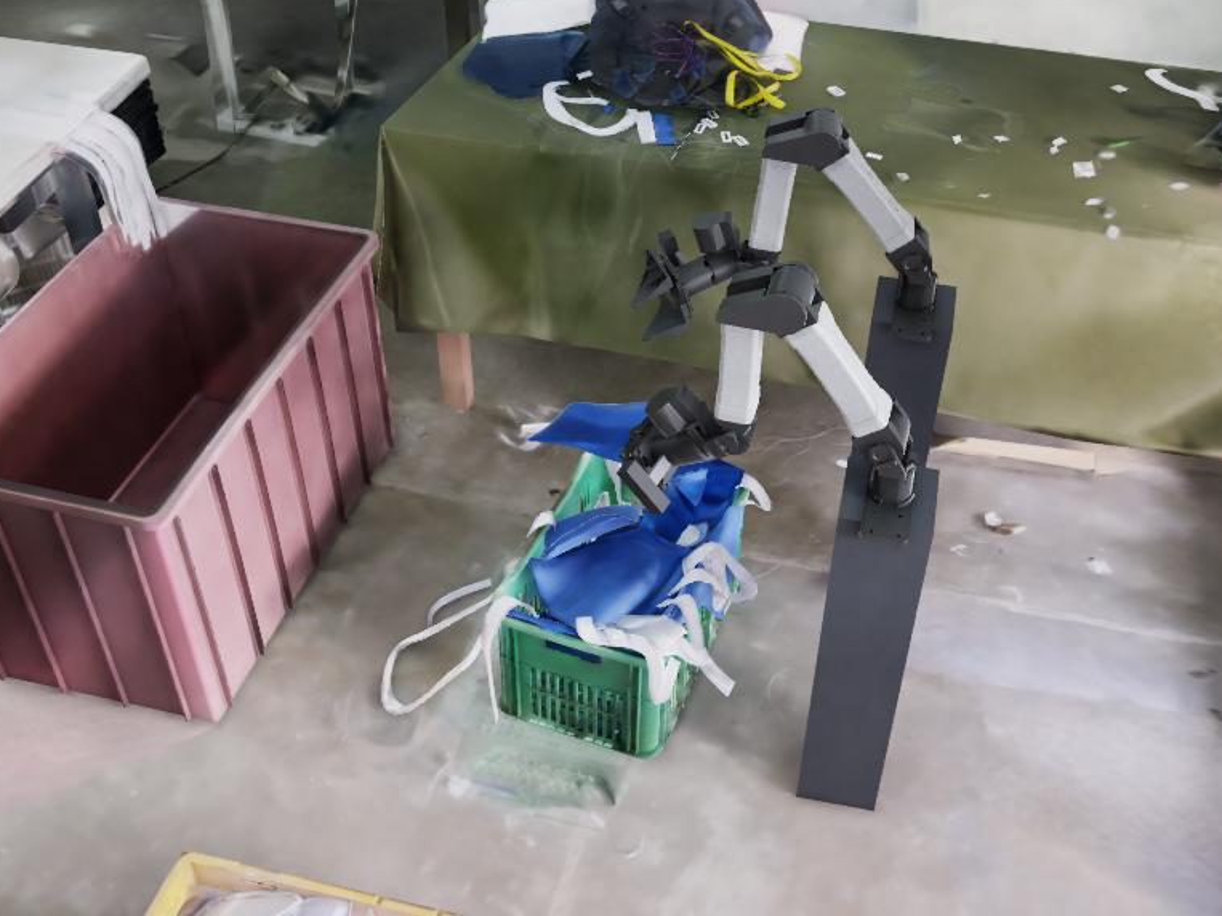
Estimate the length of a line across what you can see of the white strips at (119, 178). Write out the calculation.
True size ≈ 28.5 cm
Endpoints: (82, 124), (163, 244)
Apparent size = √((163 - 82)² + (244 - 124)²) = 145 px
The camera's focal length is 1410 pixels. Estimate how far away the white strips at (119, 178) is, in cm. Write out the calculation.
Distance from the camera = focal length · true size / apparent size = 1410 · 28.5 / 145 = 277.1 cm
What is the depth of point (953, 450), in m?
3.21
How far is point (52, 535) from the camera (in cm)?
231.8
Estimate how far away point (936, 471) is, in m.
2.15
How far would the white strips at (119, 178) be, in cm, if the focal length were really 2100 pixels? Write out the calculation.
Distance from the camera = focal length · true size / apparent size = 2100 · 28.5 / 145 = 412.8 cm
